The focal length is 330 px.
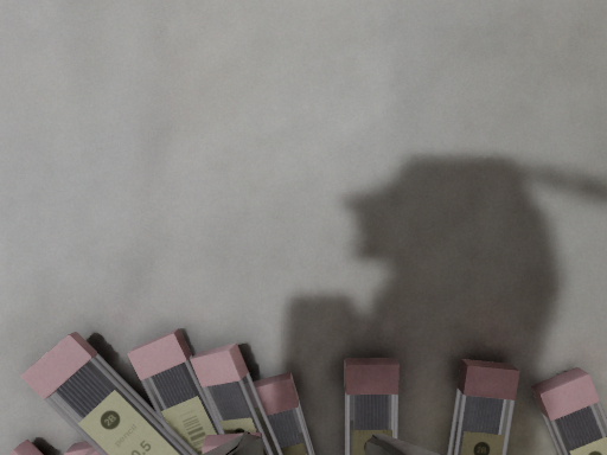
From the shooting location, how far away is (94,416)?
0.345ft

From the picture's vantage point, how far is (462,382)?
0.369 ft

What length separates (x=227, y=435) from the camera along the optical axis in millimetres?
104

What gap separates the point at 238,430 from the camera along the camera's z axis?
0.11 m

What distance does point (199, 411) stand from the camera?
113 mm

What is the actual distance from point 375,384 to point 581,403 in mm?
71

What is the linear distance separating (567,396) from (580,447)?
19 millimetres

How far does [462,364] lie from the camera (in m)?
0.11

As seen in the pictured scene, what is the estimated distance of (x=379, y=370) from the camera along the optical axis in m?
0.11

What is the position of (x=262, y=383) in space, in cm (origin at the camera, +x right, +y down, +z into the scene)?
(-1.4, 5.4, 11.4)

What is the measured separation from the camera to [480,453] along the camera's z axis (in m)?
0.11

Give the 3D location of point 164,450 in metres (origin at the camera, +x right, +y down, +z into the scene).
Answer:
(-0.046, 0.074, 0.108)

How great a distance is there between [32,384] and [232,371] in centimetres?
6.3

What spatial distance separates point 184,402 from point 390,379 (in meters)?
0.07

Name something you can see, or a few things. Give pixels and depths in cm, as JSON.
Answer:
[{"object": "pink capped clear case", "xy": [102, 403], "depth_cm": 10.6}]
